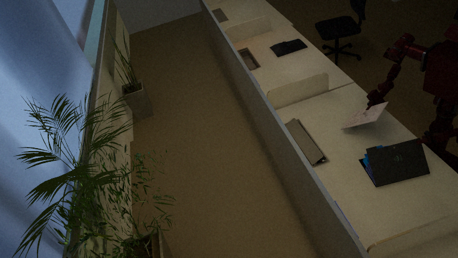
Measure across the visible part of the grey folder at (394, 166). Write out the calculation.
Real size ≈ 22.7 cm
Endpoints: (389, 145), (398, 181)
Apparent size = √((398 − 389)² + (181 − 145)²) = 37 px
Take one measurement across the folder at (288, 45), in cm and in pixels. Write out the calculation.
Real size ≈ 34.1 cm
Endpoints: (273, 51), (303, 41)
Apparent size = √((303 − 273)² + (51 − 41)²) = 32 px
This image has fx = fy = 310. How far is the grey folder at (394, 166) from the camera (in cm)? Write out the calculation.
Depth = focal length × real size / apparent size = 310 × 22.7 / 37 = 190.2 cm
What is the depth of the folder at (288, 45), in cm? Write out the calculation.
Depth = focal length × real size / apparent size = 310 × 34.1 / 32 = 330.3 cm
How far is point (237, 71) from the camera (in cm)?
326.4
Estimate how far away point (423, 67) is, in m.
1.98
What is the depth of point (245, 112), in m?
3.90
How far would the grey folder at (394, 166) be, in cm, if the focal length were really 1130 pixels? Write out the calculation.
Depth = focal length × real size / apparent size = 1130 × 22.7 / 37 = 693.3 cm
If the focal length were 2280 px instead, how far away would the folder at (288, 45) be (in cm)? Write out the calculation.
Depth = focal length × real size / apparent size = 2280 × 34.1 / 32 = 2429.6 cm
